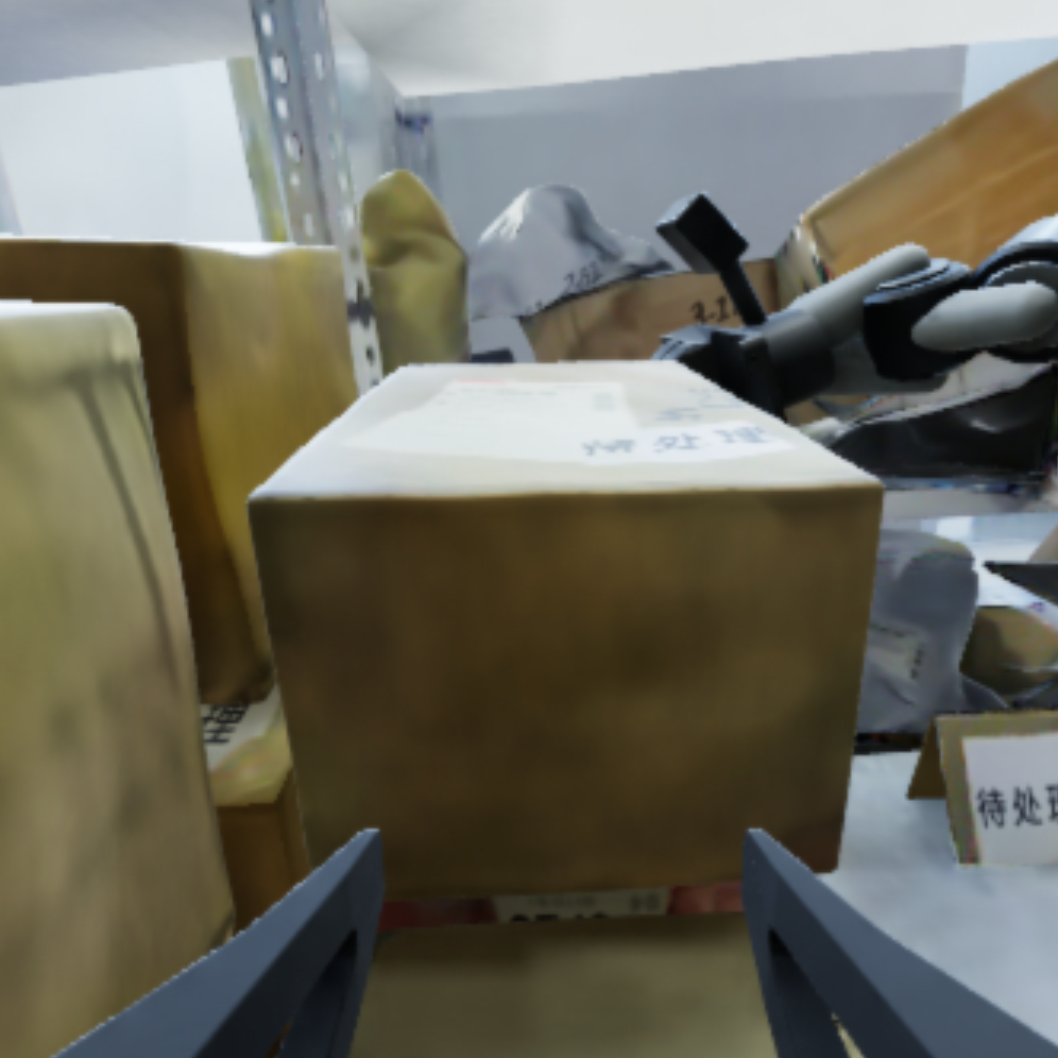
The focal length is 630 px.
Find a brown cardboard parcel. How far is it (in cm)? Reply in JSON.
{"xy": [444, 623], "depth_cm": 13.9}
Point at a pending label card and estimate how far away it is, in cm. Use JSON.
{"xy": [1011, 785], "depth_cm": 40.3}
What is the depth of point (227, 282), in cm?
18.1
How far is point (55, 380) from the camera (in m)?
0.11
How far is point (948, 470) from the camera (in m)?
0.49
